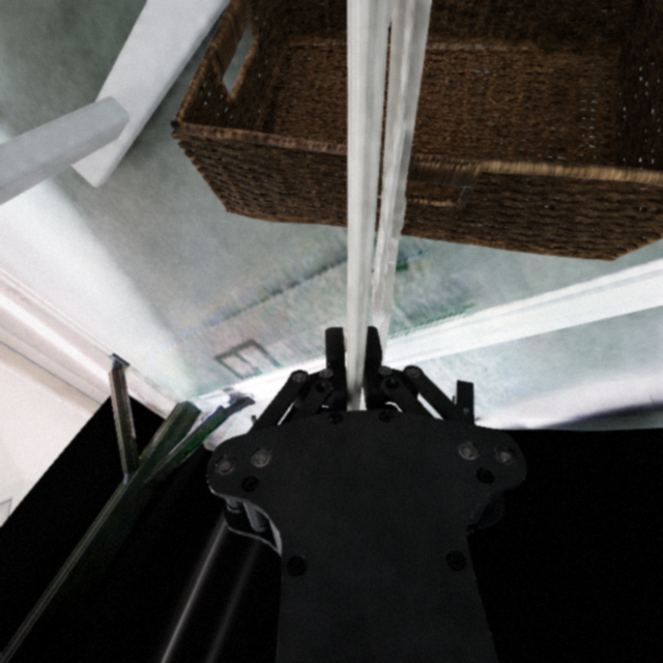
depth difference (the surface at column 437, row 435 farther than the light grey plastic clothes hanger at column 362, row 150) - 4.2 centimeters
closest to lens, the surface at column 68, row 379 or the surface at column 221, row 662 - the surface at column 221, row 662
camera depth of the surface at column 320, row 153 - 24.8 centimeters
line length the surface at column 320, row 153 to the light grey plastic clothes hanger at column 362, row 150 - 20.0 centimeters
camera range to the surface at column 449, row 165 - 22.5 centimeters
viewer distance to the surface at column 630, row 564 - 60.8 centimeters
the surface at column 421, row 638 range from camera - 7.4 centimeters
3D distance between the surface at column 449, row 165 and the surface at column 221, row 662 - 96.2 centimeters
